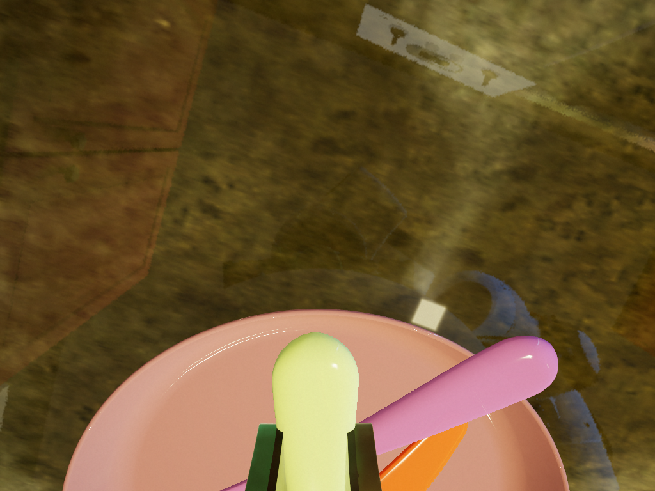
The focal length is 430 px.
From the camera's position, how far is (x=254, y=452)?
0.11 m

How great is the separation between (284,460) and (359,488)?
0.03 meters

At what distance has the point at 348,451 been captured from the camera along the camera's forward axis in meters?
0.11

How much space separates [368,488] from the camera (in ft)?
0.32

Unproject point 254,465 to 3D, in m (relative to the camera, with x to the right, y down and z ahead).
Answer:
(-0.018, 0.053, 0.104)

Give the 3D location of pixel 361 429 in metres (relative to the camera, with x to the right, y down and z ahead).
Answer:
(0.009, 0.049, 0.116)

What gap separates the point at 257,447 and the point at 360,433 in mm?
27

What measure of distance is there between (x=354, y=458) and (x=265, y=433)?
0.02m

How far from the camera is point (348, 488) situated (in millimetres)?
101

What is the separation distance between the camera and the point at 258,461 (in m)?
0.10

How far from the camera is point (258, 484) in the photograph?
0.10 metres

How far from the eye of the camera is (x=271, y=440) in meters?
0.11

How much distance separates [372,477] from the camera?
10.1 centimetres
